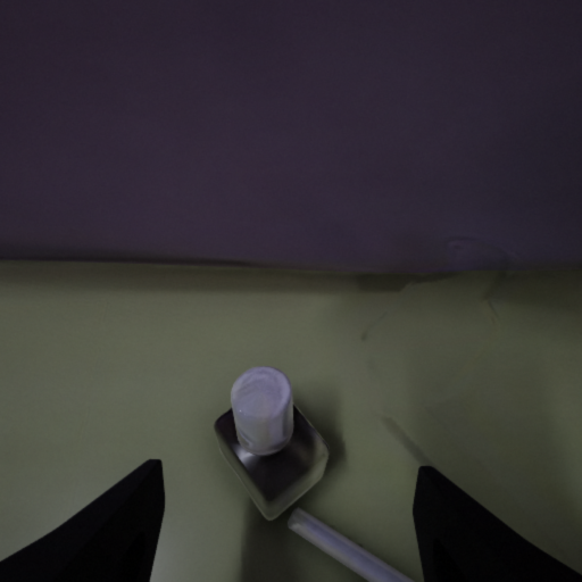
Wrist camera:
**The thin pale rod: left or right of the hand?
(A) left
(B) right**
B

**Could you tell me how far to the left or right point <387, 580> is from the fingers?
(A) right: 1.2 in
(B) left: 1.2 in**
A

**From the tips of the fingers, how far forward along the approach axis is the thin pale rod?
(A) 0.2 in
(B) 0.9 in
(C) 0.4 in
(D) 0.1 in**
B

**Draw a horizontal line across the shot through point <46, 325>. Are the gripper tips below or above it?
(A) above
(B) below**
B

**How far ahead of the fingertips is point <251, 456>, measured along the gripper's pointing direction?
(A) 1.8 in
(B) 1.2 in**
B

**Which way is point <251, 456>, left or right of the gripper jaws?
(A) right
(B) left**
B

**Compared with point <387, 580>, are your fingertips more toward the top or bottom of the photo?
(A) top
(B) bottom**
A

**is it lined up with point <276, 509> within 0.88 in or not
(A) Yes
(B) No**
B

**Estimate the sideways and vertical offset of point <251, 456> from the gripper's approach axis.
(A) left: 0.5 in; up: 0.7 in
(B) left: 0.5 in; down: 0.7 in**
B

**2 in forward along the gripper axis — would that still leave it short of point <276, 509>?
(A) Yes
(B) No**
B

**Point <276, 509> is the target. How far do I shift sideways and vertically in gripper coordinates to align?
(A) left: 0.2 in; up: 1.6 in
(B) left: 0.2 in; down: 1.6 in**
B

